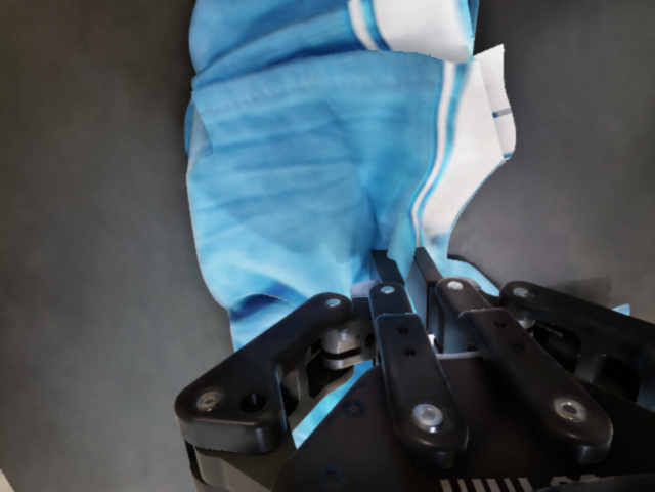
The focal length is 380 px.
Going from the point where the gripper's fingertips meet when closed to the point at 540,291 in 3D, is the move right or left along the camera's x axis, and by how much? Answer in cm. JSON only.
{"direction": "right", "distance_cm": 3.5}

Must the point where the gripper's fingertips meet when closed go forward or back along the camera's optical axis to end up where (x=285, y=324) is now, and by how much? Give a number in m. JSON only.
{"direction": "back", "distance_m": 0.061}

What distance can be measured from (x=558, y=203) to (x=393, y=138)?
4.18 inches

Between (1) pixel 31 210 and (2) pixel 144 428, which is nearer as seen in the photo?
(1) pixel 31 210

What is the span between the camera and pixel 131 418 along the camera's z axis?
0.767 feet

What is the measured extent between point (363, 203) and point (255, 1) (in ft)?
0.288

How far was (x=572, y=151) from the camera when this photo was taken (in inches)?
7.36

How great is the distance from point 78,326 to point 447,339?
0.194 meters

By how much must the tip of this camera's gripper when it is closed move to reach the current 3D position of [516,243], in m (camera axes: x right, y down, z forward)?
(0.071, -0.011, 0.035)

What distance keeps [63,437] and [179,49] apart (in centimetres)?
23.7

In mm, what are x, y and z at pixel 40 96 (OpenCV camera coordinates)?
(-122, -63, 162)

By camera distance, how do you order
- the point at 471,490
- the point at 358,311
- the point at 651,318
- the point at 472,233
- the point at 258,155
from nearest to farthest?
the point at 471,490 < the point at 358,311 < the point at 258,155 < the point at 472,233 < the point at 651,318

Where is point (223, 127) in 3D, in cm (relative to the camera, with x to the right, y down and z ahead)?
(-4.0, -4.5, 14.7)

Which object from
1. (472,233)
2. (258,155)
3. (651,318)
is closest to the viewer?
(258,155)

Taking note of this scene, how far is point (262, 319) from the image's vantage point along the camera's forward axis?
6.91 inches

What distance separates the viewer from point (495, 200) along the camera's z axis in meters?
0.194

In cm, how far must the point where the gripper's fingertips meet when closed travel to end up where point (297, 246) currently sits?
4.5

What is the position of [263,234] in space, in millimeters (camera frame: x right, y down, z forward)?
(-26, -5, 155)

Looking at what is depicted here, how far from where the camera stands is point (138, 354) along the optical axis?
0.216 m

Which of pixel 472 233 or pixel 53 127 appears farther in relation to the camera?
pixel 472 233

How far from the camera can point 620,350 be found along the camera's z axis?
0.097 m

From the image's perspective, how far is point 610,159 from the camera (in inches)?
7.48

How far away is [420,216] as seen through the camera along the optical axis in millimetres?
156

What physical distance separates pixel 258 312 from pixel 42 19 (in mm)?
147

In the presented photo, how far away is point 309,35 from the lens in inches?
5.22

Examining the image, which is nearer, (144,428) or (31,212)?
(31,212)

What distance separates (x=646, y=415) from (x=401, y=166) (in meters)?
0.105
